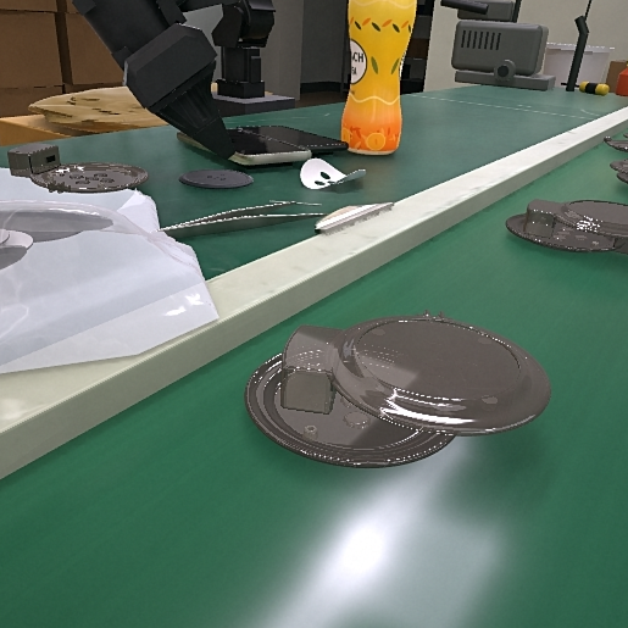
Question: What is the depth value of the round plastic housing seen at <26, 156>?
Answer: About 49.7 cm

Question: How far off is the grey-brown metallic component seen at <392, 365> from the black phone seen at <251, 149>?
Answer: About 42.3 cm

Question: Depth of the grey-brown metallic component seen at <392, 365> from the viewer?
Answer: About 24.2 cm

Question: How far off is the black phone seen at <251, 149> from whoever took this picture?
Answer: About 61.3 cm

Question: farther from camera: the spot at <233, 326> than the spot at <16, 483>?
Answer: Yes

